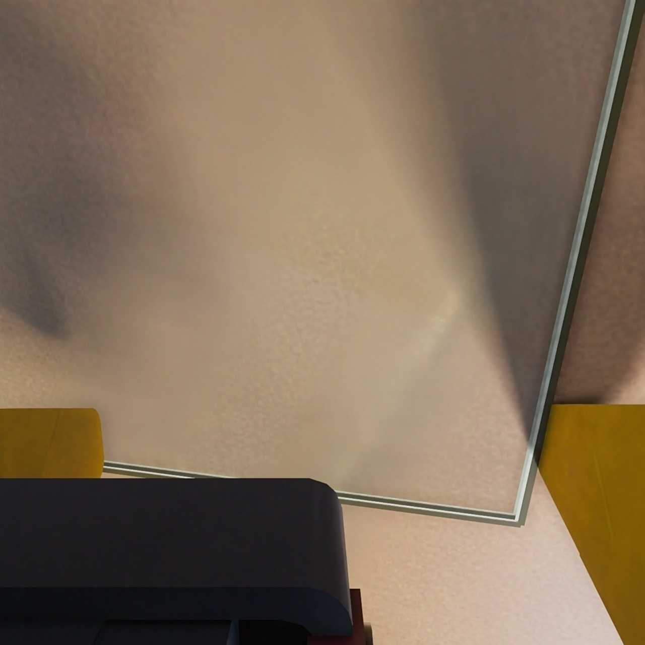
Q1. Where along the depth axis is point (621,602), counting from the camera, in meters? Roughly is fine.
A1. 0.08

Q2. Where along the depth axis is point (641,526), counting from the camera, in meters? Roughly is fine.
A2. 0.08

Q3. Where along the depth axis is point (560,504), counting from the camera, in meters? Roughly is fine.
A3. 0.10

Q4. Where along the depth axis is point (69,549), counting from the camera, in meters? Roughly is fine.
A4. 0.02

Q5. Where along the depth axis is point (637,503), counting from the camera, in meters? Roughly is fine.
A5. 0.08

Q6. Where along the depth axis is point (33,459), counting from the camera, in meters? Roughly is fine.
A6. 0.09

Q7. Depth of point (615,579) from the viewer, in meters? Roughly is fine.
A7. 0.08

Q8. Let me check the distance from point (33,459) to point (560,504). In meters, please. Roughly is fine.
A8. 0.10

